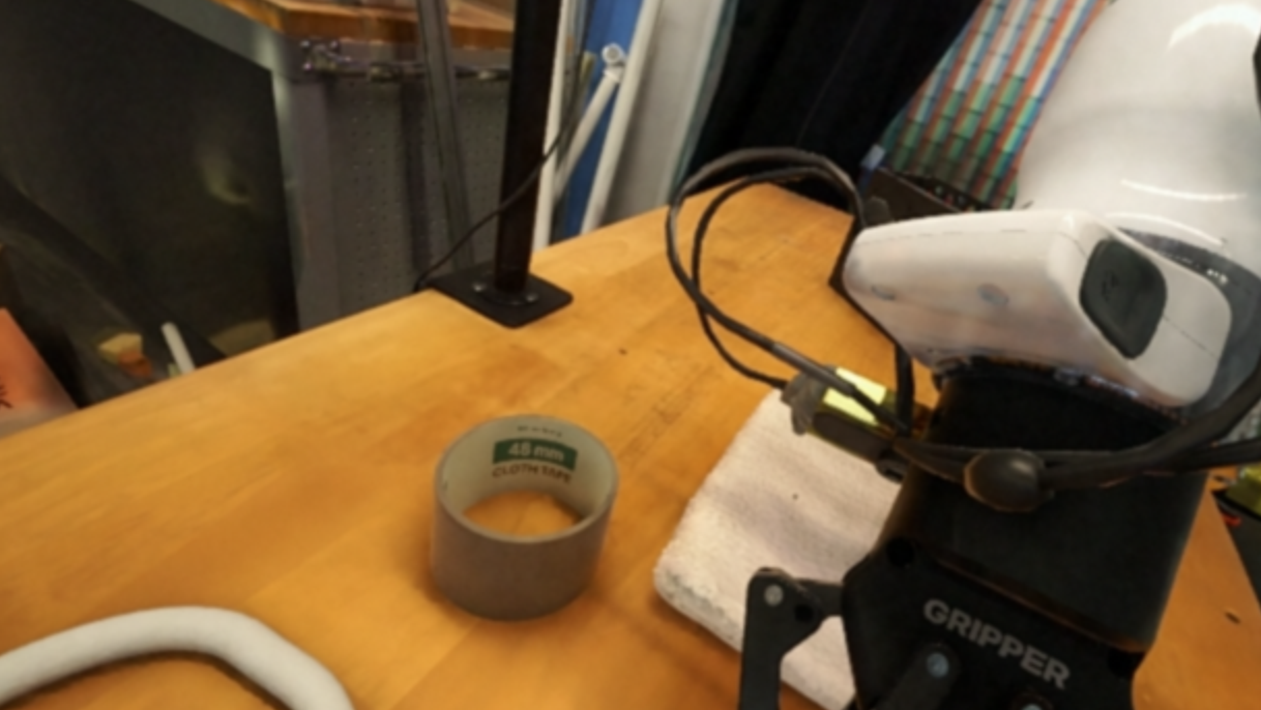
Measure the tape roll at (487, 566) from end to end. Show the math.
True size ~ 9.2 cm
Edges: (519, 620), (528, 414)
Size in the image = sqrt((528 - 519)**2 + (620 - 414)**2) = 206 px
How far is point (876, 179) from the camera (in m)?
0.596
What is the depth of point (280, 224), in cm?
104.4
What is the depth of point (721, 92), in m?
1.078
